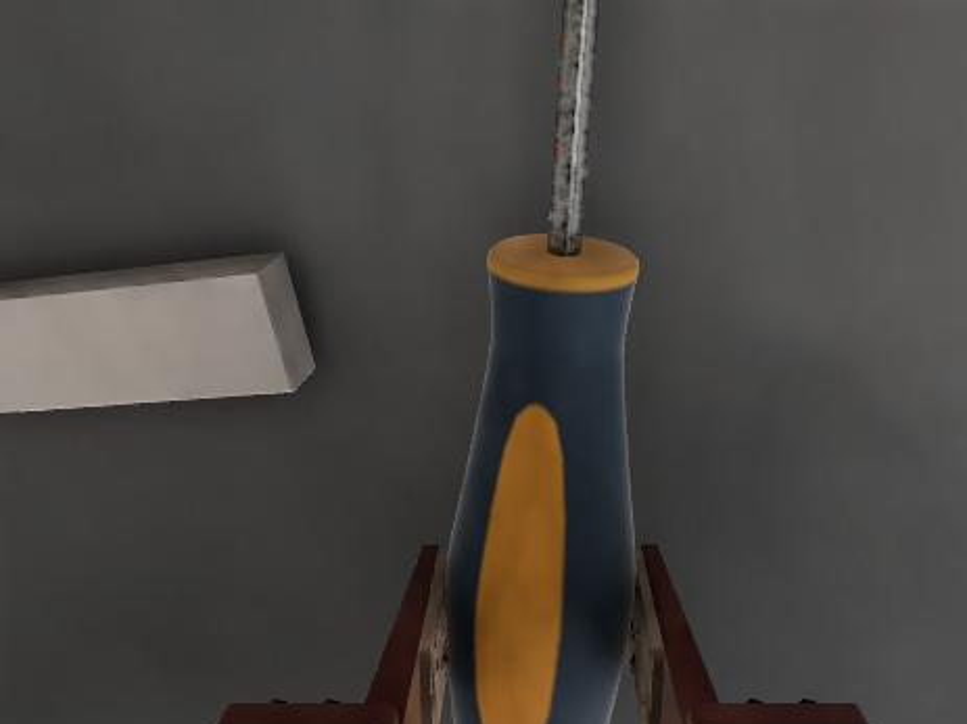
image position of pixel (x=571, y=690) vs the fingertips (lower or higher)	Lower.
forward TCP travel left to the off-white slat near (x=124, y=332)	3 cm.
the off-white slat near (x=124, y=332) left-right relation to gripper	Left.
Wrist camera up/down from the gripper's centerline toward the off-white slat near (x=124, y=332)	Up.
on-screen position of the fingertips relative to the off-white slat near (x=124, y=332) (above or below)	Below.
